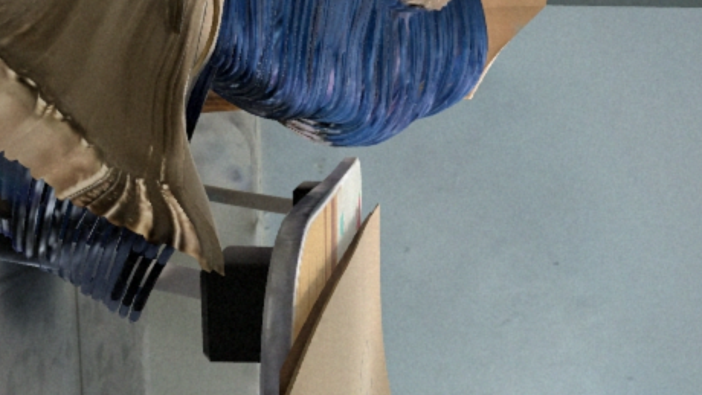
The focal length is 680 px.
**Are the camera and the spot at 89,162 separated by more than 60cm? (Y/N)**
N

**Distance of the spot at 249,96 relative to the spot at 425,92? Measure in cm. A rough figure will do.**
around 13cm

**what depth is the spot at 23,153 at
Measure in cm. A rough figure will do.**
around 25cm

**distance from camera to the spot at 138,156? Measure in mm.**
around 238mm

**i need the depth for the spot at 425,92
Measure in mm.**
around 504mm

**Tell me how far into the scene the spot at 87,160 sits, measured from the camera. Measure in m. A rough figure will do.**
around 0.24m

